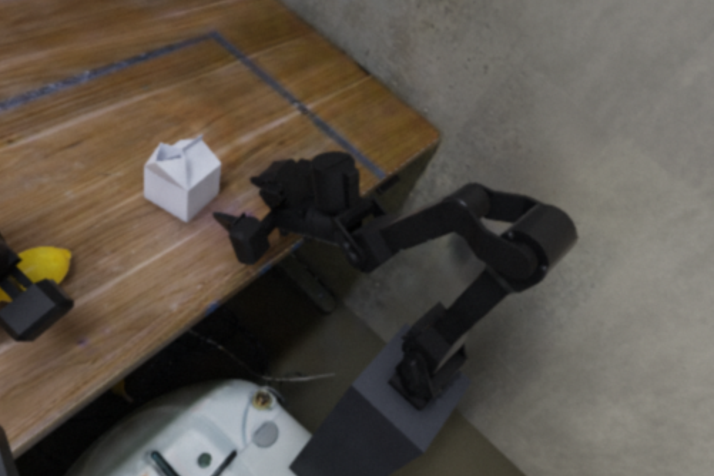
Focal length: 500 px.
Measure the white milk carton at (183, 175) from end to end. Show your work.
Actual size ≈ 12.3 cm
Edge pixels: (162, 207), (205, 144)
Apparent size = √((205 - 162)² + (207 - 144)²) = 76 px
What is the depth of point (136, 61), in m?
0.950
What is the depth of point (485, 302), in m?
0.552
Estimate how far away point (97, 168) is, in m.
0.794
